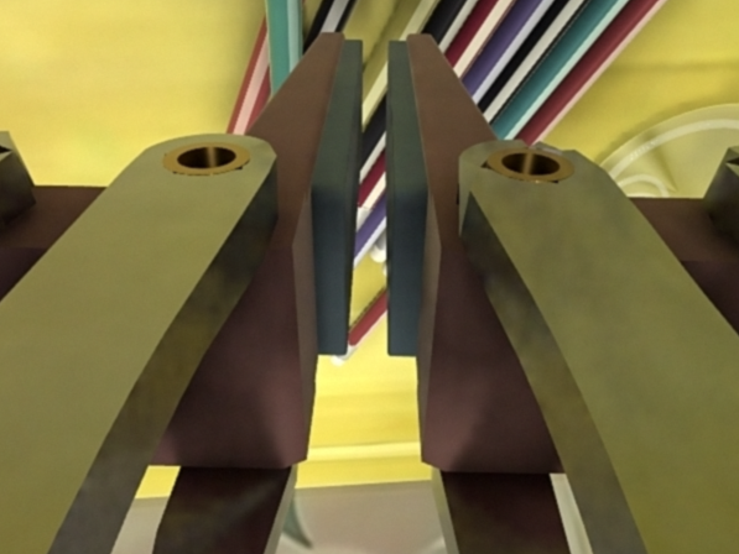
Q1. Let me know the depth of the point at [142, 198]. Answer in centimetres. Format: JSON
A1. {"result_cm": 3.7}

Q2. How much distance lies between the point at [26, 10] and the point at [142, 198], point to point? Answer in centimetres. Format: JSON
A2. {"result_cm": 13.0}

Q3. Checking: how far is the point at [707, 218] from my camera right now? Answer in centimetres. Format: JSON
A3. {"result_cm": 4.6}

Q4. Estimate how far from the lens the point at [66, 129] is. Answer in centimetres. Format: JSON
A4. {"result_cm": 16.2}

Q5. How far is the point at [26, 10] from where the picture was taken? Answer in centimetres. Format: JSON
A5. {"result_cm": 13.7}

Q6. The point at [462, 36] — depth? Answer in centimetres. Format: JSON
A6. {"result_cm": 14.2}

Q7. Find the depth of the point at [696, 382]. Answer in centimetres. Format: JSON
A7. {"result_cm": 2.4}

